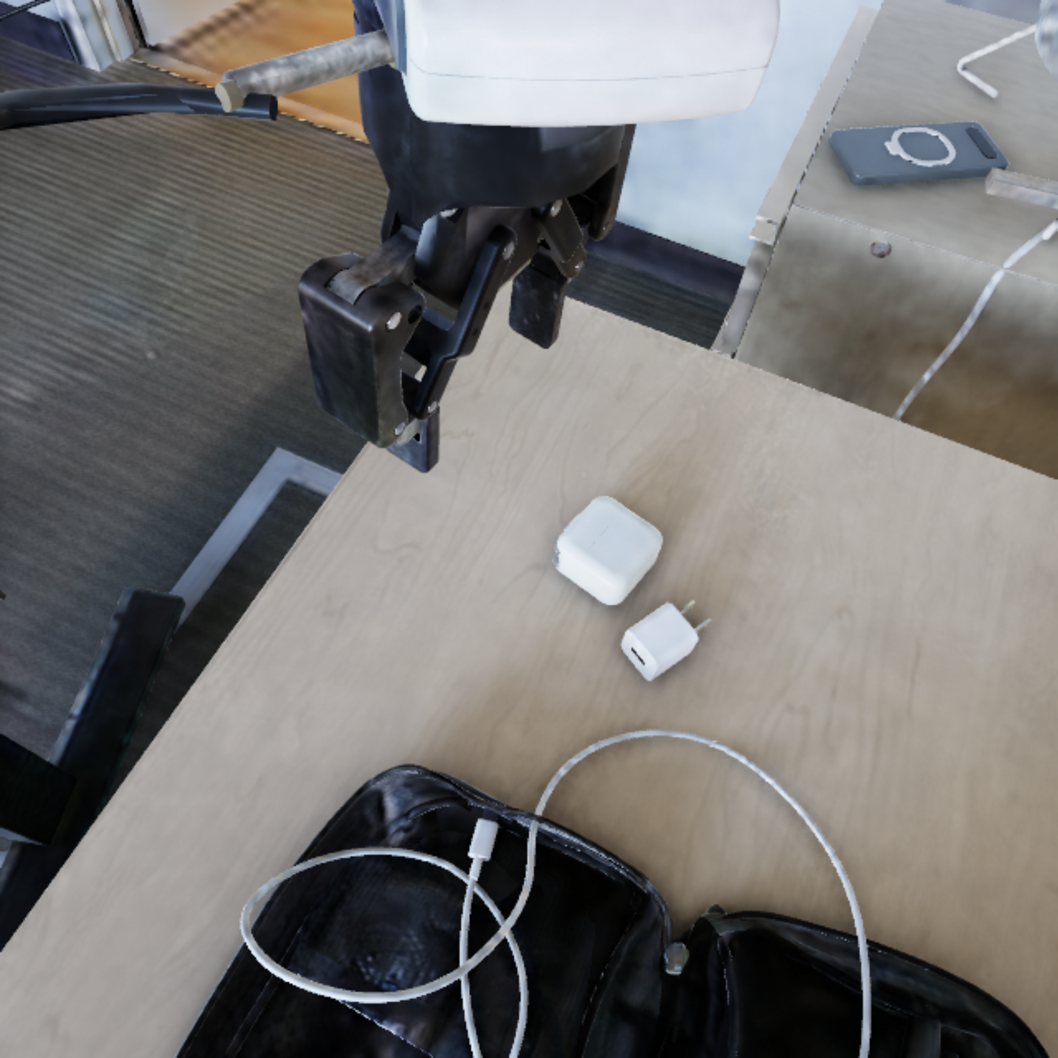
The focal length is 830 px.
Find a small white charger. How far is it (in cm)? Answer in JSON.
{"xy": [676, 638], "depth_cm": 41.6}
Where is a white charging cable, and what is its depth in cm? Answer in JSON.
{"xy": [483, 837], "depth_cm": 36.9}
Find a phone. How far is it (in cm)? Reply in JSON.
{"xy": [936, 152], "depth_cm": 71.1}
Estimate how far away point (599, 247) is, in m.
1.66
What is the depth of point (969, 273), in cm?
66.6
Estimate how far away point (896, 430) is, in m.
0.52
